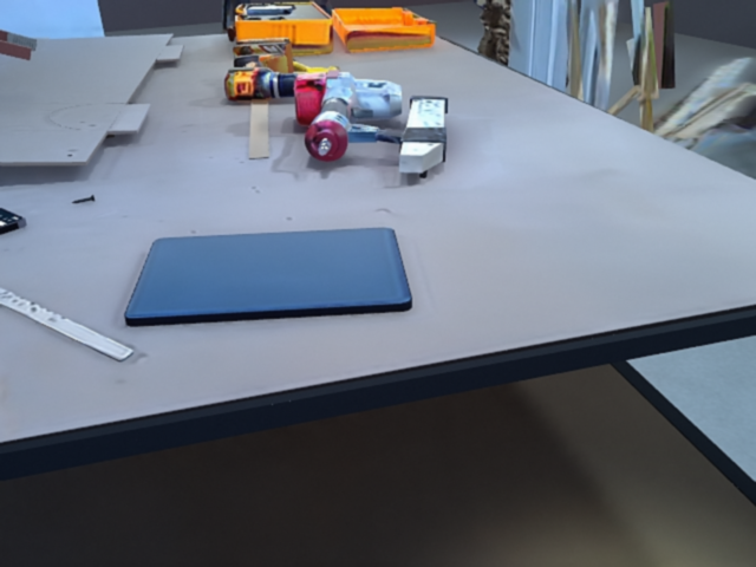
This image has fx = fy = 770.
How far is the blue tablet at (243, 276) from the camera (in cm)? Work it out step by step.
Physical size ~ 25.7 cm
Edges: (137, 283), (403, 268)
Size in pixels = sqrt((403 - 137)**2 + (283 - 268)**2) = 266 px
Distance = focal length * physical size / size in pixels = 770 * 25.7 / 266 = 74.4 cm
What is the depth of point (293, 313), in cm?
68.8
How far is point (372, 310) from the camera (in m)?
0.691
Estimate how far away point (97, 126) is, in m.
1.201
